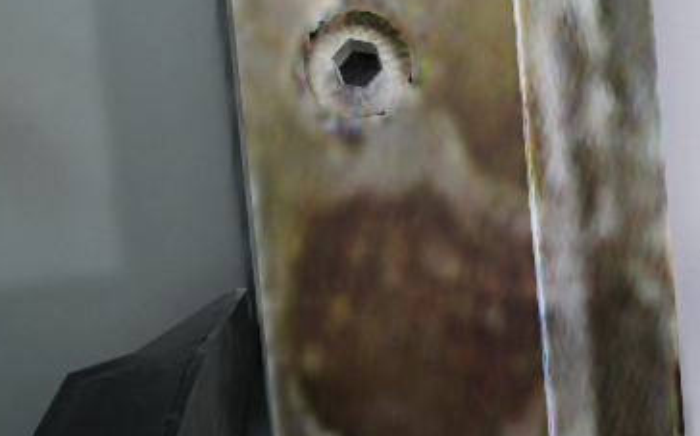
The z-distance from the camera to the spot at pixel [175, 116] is 16 centimeters.
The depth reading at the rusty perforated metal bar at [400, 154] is 11 centimeters.
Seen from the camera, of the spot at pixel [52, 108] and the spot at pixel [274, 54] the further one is the spot at pixel [52, 108].
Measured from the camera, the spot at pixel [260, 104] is 12 centimeters away.
